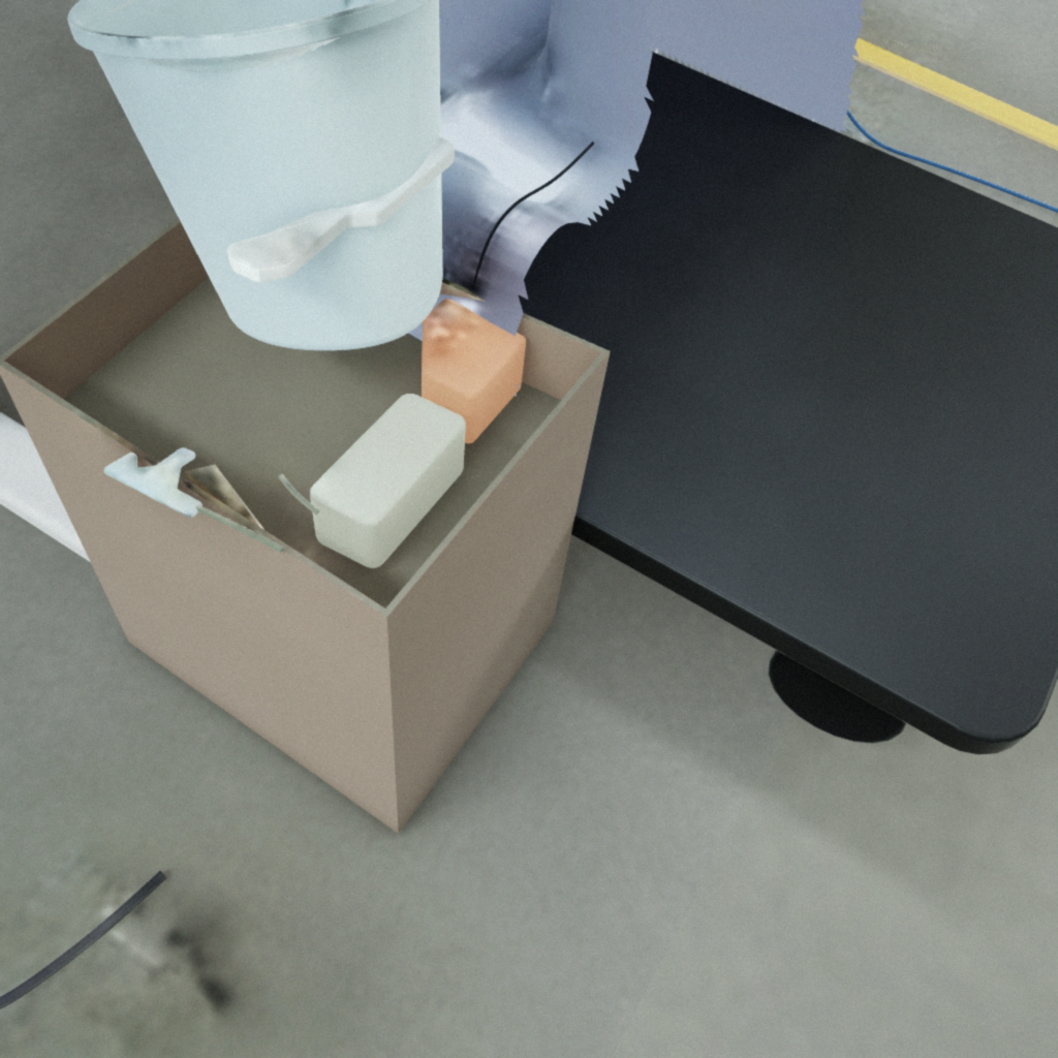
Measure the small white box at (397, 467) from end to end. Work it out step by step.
Real size: about 11.1 cm
Edge pixels: (328, 547), (448, 409)
Apparent size = sqrt((448 - 328)^2 + (547 - 409)^2) = 183 px
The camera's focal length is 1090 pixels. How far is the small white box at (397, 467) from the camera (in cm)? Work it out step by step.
Distance from the camera = focal length * real size / apparent size = 1090 * 11.1 / 183 = 66.1 cm
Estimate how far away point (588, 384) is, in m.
0.69
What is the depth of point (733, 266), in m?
1.01
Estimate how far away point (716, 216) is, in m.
1.05
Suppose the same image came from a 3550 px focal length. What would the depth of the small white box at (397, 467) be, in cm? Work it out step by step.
Distance from the camera = focal length * real size / apparent size = 3550 * 11.1 / 183 = 215.3 cm
